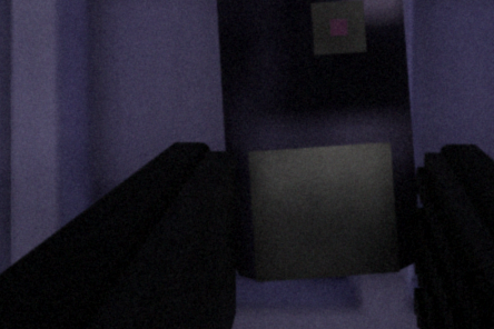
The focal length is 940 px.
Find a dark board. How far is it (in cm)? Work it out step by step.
Pixel: (303, 138)
Opposite edges: (221, 77), (406, 64)
Apparent span = √((406 − 221)² + (77 − 64)²) = 185 px
Real span ≈ 2.2 cm
Depth = focal length × real span ÷ apparent span = 940 × 2.2 ÷ 185 = 11.2 cm
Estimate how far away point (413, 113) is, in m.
0.157
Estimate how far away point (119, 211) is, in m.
0.077
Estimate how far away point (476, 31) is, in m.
0.158
